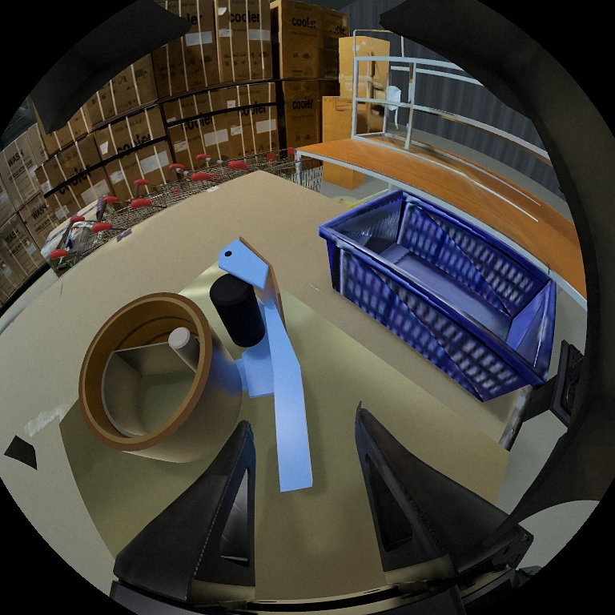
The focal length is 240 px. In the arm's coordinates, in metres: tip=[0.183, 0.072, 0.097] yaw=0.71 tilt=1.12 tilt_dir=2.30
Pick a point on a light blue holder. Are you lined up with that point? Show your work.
Light blue holder: at (277, 367)
Going straight down, the gripper lands at: (306, 435)
Offset right in the image: about -0.010 m
Offset up in the image: about 0.024 m
Image right, in the arm's axes = (cos(yaw), sin(yaw)) = (cos(0.71), sin(0.71)) = (0.758, 0.652)
Image up, in the arm's axes = (-sin(yaw), cos(yaw)) = (-0.652, 0.758)
Move = offset right * image right + offset up * image up = -0.010 * (0.758, 0.652) + 0.024 * (-0.652, 0.758) = (-0.023, 0.012) m
Goal = tip + move = (0.183, 0.072) + (-0.023, 0.012) = (0.160, 0.084) m
Distance to move = sqrt((-0.023)^2 + 0.012^2) = 0.026 m
Lined up (within 0.02 m)? 0.026 >= 0.02, so no
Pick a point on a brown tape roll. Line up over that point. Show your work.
Brown tape roll: at (124, 328)
Going straight down, the gripper lands at: (306, 435)
Offset right in the image: about -0.107 m
Offset up in the image: about 0.051 m
Image right, in the arm's axes = (cos(yaw), sin(yaw)) = (cos(0.71), sin(0.71)) = (0.758, 0.652)
Image up, in the arm's axes = (-sin(yaw), cos(yaw)) = (-0.652, 0.758)
Move = offset right * image right + offset up * image up = -0.107 * (0.758, 0.652) + 0.051 * (-0.652, 0.758) = (-0.114, -0.031) m
Goal = tip + move = (0.183, 0.072) + (-0.114, -0.031) = (0.069, 0.041) m
Distance to move = sqrt((-0.114)^2 + (-0.031)^2) = 0.118 m
Lined up before moving (within 0.02 m)? 0.118 >= 0.02, so no
